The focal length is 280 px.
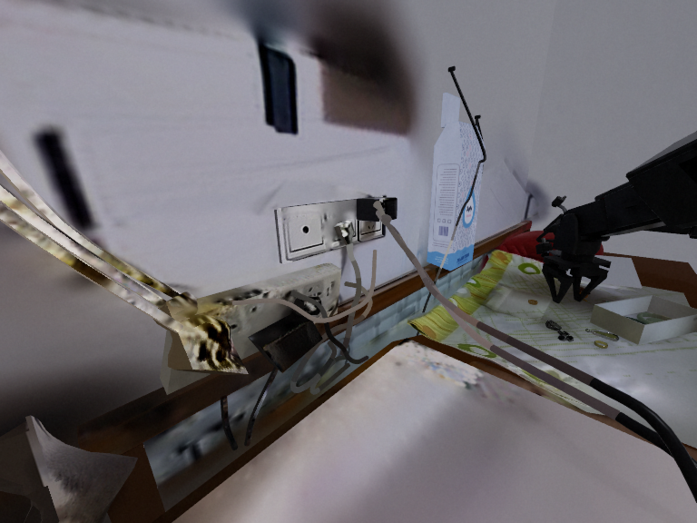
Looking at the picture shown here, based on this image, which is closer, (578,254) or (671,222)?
(671,222)

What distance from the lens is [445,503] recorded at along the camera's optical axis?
189 millimetres

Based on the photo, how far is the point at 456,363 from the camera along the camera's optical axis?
32.6 cm

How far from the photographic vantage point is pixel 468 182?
0.69 m

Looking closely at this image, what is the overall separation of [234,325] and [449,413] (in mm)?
266

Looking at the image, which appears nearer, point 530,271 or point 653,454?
point 653,454

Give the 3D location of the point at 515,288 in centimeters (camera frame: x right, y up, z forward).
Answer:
(52.3, -8.4, 86.1)

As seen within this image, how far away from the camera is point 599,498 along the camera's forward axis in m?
0.19

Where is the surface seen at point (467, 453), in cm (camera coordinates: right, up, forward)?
(9.6, -15.5, 22.2)

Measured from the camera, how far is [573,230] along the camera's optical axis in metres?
0.56

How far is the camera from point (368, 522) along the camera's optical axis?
180 mm

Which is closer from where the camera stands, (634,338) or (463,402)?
(463,402)

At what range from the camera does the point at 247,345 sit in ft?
1.25

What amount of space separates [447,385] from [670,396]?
0.45 metres

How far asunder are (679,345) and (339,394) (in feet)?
2.45

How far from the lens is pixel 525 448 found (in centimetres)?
22.6

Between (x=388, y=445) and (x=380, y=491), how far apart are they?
0.120ft

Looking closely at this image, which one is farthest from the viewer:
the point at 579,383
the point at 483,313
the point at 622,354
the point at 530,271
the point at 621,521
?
the point at 530,271

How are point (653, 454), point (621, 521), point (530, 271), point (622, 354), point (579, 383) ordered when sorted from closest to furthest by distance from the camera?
point (621, 521) → point (653, 454) → point (579, 383) → point (622, 354) → point (530, 271)

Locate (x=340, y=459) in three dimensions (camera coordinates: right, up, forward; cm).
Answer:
(-0.6, -15.8, 22.0)

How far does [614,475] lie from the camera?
0.20m

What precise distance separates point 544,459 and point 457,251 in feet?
1.83
